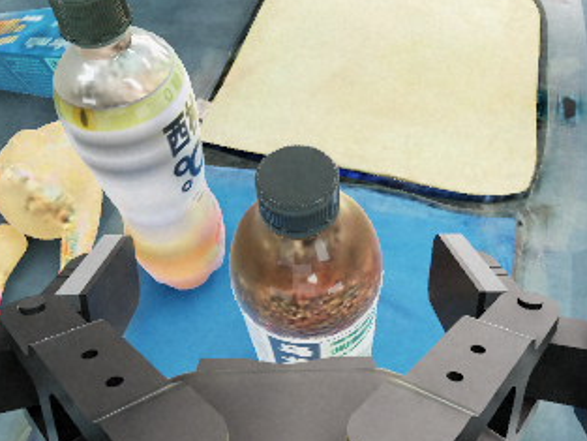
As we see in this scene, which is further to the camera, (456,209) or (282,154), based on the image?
(456,209)

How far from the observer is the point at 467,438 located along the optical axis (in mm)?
66

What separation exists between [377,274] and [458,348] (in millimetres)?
126

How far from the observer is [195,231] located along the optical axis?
326mm

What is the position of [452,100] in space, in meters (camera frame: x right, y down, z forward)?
(0.142, -0.105, 0.465)

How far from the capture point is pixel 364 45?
0.518 meters

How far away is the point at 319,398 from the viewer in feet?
0.264

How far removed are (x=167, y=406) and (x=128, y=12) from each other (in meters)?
0.206

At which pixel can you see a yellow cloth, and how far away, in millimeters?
(353, 92), 480 millimeters

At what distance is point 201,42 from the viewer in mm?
545

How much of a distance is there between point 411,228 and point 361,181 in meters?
0.061

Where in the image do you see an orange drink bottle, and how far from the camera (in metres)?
(102, 98), 0.234 metres

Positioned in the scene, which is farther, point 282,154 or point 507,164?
point 507,164

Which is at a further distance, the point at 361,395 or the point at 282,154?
the point at 282,154

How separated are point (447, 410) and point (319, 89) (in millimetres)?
443

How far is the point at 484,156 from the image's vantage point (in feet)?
1.388

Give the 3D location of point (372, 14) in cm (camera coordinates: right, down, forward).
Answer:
(8.2, -21.0, 54.6)

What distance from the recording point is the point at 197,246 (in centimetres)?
33.2

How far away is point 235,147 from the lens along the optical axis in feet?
1.474
